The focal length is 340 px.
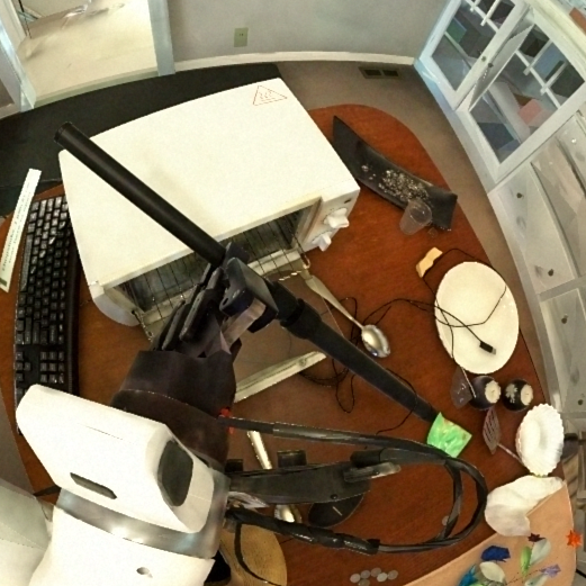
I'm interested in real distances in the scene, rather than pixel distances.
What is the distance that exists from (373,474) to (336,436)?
0.050 m

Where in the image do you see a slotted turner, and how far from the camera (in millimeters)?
(494,443), 552 millimeters

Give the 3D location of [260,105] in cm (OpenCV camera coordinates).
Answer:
(-4.3, -26.1, 42.4)

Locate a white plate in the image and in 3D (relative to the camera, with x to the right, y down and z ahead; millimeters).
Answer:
[477,293], at (381, 5, 636)

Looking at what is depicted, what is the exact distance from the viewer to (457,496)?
149 mm

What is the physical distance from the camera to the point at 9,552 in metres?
0.093

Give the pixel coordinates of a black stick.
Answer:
(191, 241)

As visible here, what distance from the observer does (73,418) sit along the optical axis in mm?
96

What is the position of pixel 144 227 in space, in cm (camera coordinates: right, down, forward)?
(-16.6, -7.2, 35.1)

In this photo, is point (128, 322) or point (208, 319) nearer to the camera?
point (208, 319)

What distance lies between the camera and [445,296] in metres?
0.615

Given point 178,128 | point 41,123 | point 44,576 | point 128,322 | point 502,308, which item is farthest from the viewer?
point 41,123

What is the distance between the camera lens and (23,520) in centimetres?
11.6

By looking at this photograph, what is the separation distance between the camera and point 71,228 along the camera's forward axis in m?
0.511

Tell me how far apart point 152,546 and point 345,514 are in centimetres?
45.9

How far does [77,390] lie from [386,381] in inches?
18.34

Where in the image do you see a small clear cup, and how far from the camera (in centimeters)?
(414, 213), 62.9 centimeters

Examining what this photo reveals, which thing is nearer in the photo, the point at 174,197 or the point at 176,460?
the point at 176,460

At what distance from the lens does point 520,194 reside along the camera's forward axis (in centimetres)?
144.8

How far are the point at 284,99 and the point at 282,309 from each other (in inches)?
12.55

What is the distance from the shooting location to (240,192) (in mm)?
382
